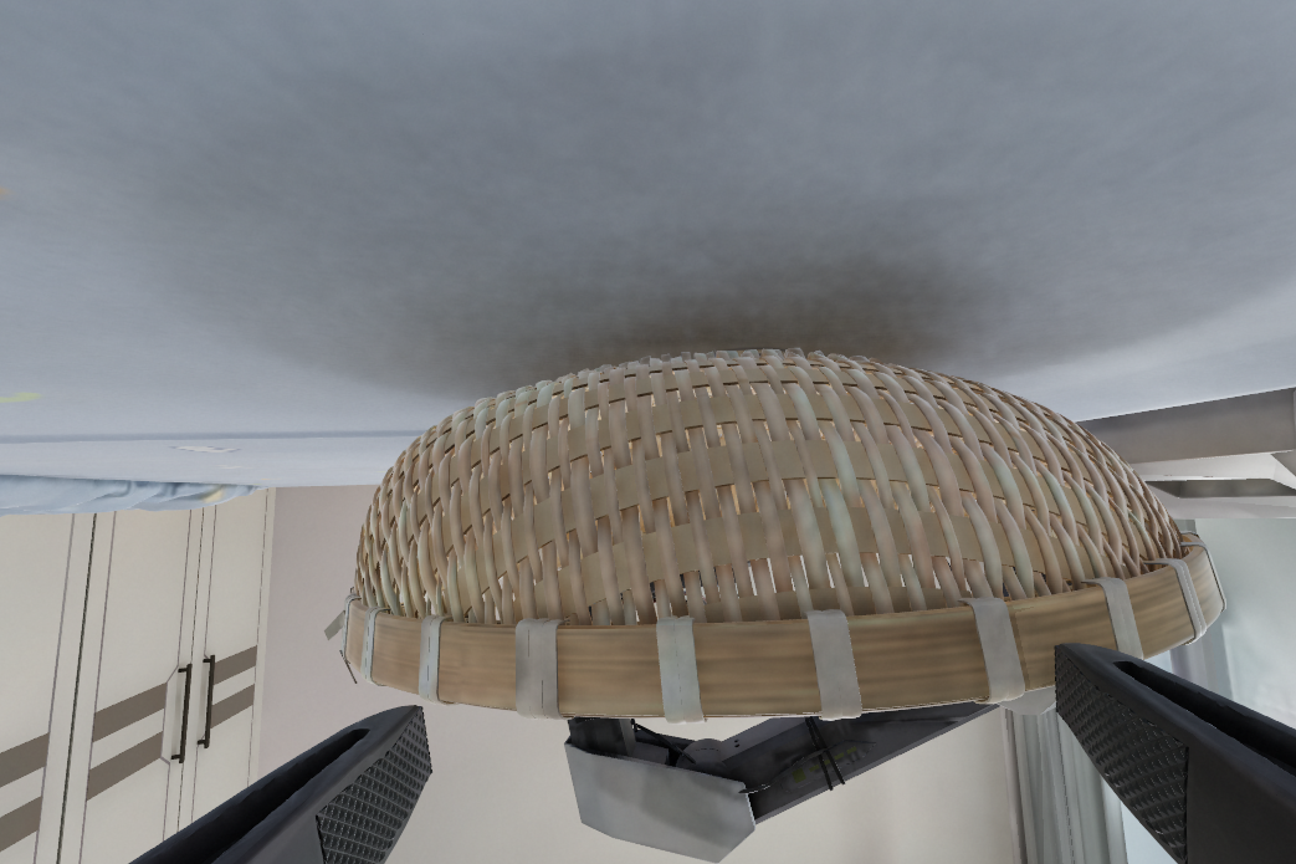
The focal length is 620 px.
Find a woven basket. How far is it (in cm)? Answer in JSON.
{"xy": [851, 468], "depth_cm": 11.9}
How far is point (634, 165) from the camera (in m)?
0.09
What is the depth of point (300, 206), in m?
0.10
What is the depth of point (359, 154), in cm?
8.4
